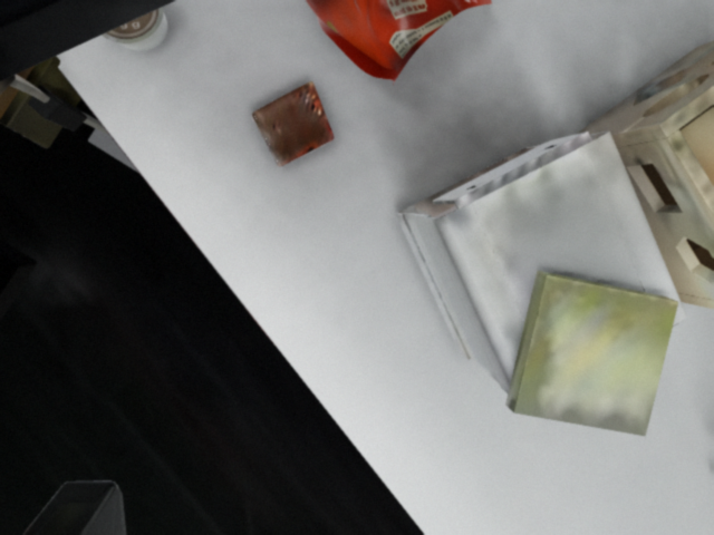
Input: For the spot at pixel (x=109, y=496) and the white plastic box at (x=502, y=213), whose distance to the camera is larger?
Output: white plastic box at (x=502, y=213)
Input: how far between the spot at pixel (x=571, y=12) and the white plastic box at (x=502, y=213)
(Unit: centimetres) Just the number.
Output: 23.2
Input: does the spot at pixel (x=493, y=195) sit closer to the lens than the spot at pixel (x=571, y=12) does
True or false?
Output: true
